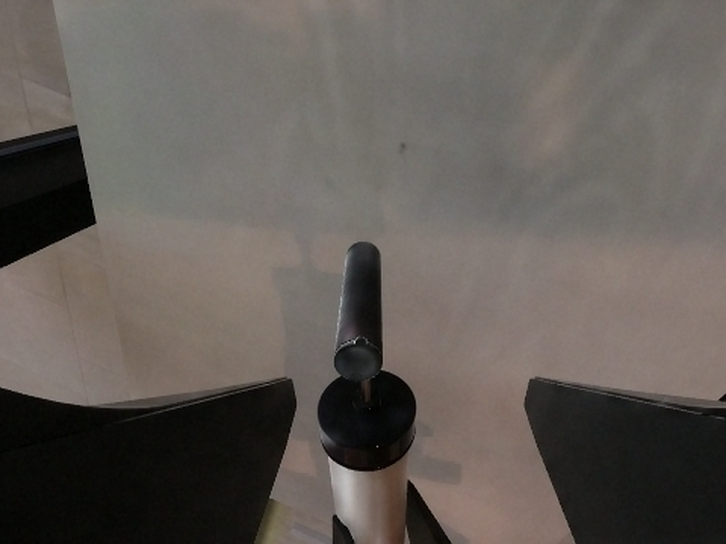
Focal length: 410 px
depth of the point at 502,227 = 20.1 cm
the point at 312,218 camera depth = 23.6 cm
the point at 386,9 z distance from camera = 17.0 cm
